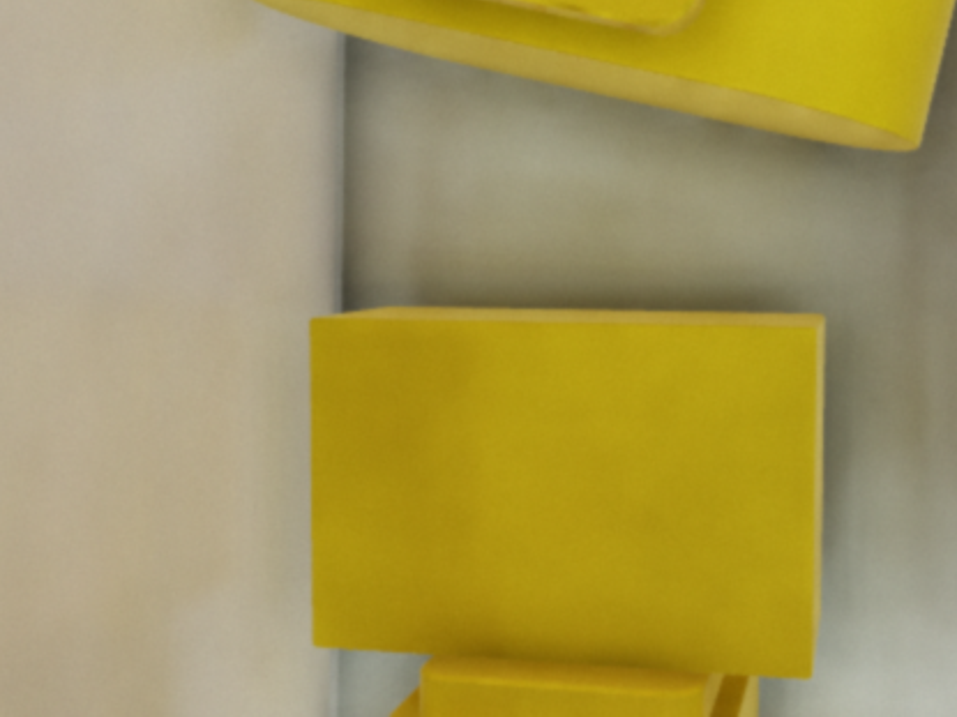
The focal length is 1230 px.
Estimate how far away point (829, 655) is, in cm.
13.5
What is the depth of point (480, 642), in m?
0.116
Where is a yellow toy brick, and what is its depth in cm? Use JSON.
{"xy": [573, 446], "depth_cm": 11.3}
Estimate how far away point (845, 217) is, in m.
0.132
